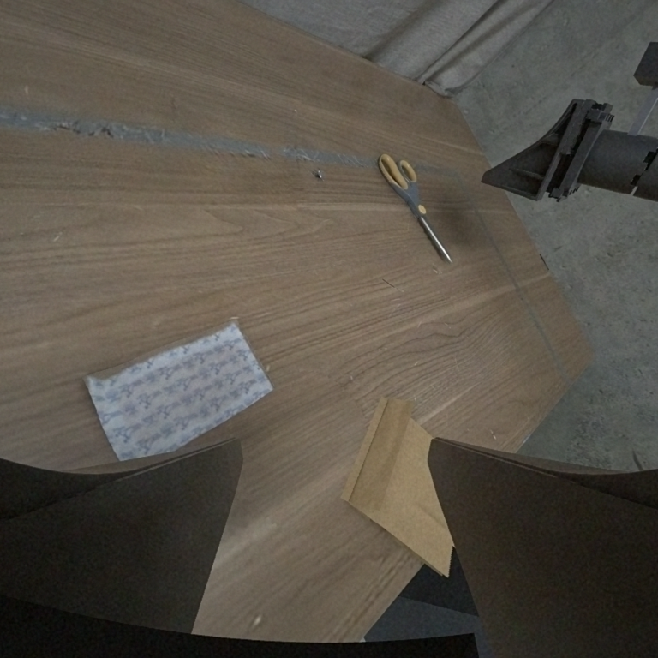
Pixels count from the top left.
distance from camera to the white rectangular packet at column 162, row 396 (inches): 10
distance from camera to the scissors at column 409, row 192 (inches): 22
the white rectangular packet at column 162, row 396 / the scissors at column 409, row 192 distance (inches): 19
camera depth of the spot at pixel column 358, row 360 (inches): 15
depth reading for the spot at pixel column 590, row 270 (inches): 31
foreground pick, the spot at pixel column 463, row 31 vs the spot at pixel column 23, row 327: spot at pixel column 23, row 327
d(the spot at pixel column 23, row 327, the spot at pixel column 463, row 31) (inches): 36
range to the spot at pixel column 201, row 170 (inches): 14
